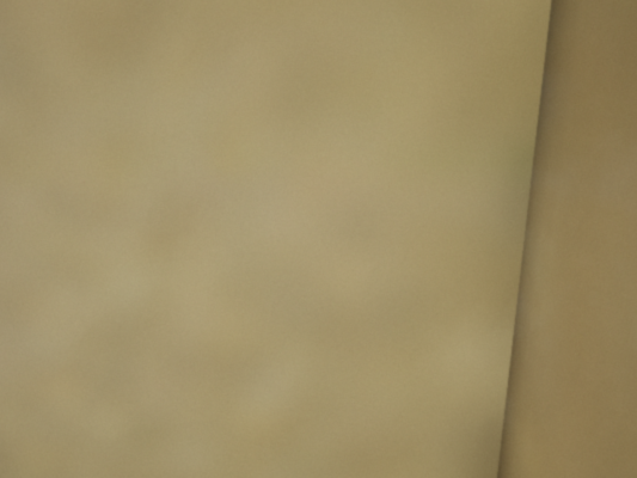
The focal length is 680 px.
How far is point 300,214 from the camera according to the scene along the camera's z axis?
1.14 meters

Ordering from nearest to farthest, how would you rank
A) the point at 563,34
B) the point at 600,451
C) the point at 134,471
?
the point at 600,451 < the point at 563,34 < the point at 134,471

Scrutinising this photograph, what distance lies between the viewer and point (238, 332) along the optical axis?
3.945 feet

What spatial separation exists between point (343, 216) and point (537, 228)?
325 mm

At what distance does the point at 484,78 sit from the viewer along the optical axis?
1081mm

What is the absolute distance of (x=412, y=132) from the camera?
110.2 cm

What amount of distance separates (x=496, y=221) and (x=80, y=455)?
2.856 feet

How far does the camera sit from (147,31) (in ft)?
3.35

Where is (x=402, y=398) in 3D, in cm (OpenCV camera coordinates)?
(15.8, 30.2, 127.6)

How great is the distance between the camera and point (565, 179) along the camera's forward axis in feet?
3.31

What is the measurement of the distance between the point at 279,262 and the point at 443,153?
33.3 centimetres

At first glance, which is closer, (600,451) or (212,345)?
(600,451)

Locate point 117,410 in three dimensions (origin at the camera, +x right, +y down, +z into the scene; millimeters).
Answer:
(-364, 311, 1237)

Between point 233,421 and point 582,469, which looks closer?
point 582,469

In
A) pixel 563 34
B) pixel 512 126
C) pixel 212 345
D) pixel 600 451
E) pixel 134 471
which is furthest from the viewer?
pixel 134 471

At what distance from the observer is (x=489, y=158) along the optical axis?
1.13 metres

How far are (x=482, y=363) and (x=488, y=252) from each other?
22.4 cm

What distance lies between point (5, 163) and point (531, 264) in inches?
34.43

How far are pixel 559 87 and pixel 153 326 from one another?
0.78 m

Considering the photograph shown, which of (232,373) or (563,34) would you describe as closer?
(563,34)

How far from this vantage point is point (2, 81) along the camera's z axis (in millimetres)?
1030

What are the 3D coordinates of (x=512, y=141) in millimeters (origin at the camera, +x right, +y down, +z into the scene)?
(323, -162, 1120)

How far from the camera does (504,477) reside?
131.0 centimetres
